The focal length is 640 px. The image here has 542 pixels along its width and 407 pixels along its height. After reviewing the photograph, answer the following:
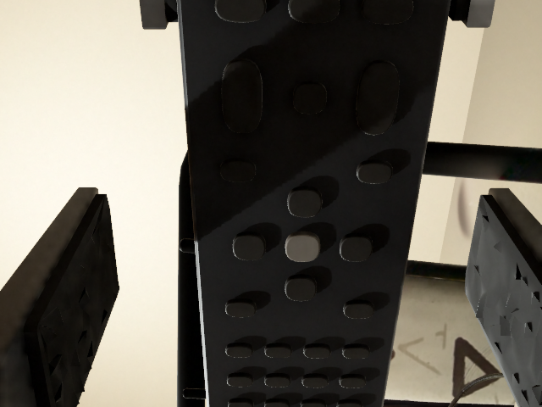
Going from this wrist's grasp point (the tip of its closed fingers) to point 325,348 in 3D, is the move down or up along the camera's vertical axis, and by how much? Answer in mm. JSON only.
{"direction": "down", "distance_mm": 25}

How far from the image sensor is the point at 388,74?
0.360 ft

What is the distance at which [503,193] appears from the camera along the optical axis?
0.13 m

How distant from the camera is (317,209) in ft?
0.41

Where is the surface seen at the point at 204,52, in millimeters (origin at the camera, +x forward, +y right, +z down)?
(109, -11, -26)

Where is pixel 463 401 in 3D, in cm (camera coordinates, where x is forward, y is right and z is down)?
(61.6, 18.6, 19.1)

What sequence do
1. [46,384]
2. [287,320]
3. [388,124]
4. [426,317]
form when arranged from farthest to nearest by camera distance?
1. [426,317]
2. [287,320]
3. [388,124]
4. [46,384]

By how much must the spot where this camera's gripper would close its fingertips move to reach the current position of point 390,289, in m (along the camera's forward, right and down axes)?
(0.004, 0.021, 0.010)

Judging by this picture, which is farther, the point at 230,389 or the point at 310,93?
the point at 230,389

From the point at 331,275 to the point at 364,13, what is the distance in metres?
0.06

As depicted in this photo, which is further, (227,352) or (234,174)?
(227,352)

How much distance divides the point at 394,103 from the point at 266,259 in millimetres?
43

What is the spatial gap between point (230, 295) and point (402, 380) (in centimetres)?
51.2

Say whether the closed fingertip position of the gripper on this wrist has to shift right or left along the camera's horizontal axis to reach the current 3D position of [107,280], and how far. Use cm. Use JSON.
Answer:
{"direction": "left", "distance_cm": 3.7}

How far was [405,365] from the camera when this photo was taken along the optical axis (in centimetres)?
60.3

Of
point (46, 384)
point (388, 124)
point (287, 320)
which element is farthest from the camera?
point (287, 320)

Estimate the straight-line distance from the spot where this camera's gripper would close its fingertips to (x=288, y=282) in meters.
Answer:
0.009

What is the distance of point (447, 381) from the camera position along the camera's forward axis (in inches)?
23.83

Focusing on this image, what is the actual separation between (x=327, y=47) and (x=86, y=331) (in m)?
0.07

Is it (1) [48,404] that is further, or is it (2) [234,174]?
(2) [234,174]

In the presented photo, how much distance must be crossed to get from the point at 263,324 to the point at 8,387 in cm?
6.7

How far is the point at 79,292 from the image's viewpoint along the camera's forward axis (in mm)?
110

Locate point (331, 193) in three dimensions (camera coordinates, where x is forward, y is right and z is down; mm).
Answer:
(125, 12, -2)

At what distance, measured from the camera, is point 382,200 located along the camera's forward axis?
0.411 ft

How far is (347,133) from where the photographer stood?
0.385ft

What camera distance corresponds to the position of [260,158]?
12.0cm

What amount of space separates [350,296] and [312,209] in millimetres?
25
